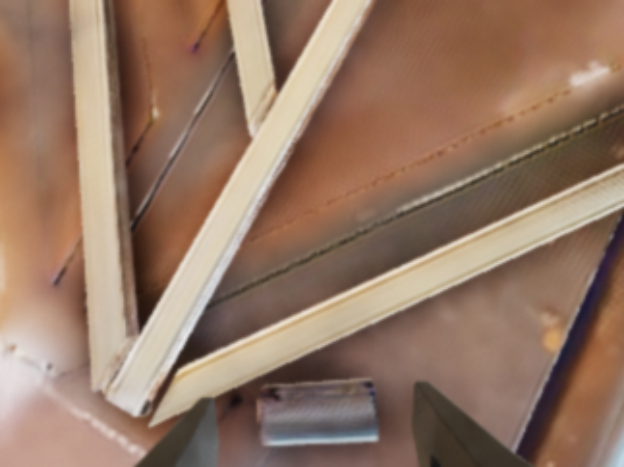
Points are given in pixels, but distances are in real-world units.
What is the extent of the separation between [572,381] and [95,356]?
156mm

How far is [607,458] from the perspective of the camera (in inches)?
6.12

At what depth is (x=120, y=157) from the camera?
6.36 inches

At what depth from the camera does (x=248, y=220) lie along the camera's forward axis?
0.15 meters

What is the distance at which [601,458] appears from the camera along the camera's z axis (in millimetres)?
155

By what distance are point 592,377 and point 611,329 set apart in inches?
0.69

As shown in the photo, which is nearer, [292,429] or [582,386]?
[292,429]

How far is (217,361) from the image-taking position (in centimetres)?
14.6

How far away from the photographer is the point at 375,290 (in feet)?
0.49

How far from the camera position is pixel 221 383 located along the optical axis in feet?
0.48

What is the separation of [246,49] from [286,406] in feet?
0.39

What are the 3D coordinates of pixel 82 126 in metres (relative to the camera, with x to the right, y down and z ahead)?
(-0.079, -0.037, 0.155)

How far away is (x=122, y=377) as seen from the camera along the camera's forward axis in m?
0.15

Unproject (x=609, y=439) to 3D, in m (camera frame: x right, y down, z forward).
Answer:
(0.093, 0.064, 0.156)

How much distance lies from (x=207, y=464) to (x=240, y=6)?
0.14 meters

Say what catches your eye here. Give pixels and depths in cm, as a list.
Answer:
- short shiny dark cylinder (337, 412): 14.0 cm
